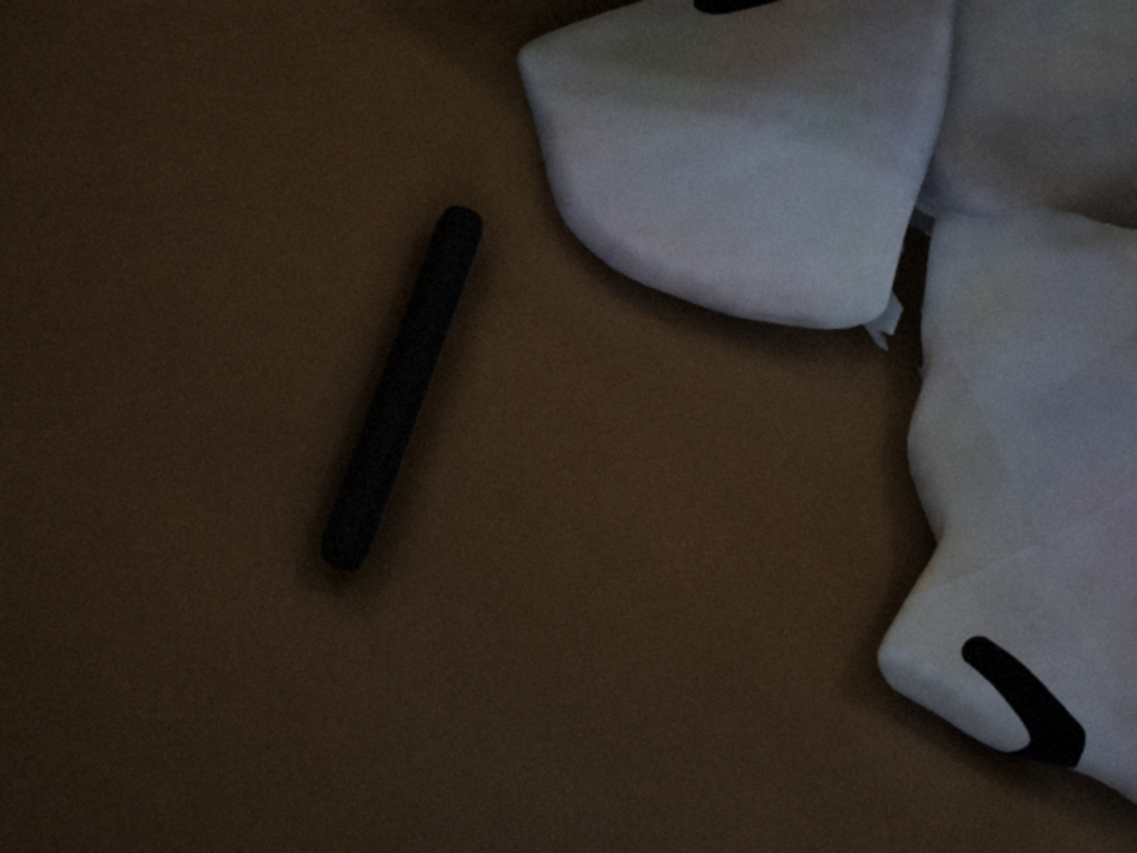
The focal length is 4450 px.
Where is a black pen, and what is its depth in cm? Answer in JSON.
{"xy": [433, 319], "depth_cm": 96.2}
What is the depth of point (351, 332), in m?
0.97
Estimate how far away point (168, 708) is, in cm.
93.3
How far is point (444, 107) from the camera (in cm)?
100.1
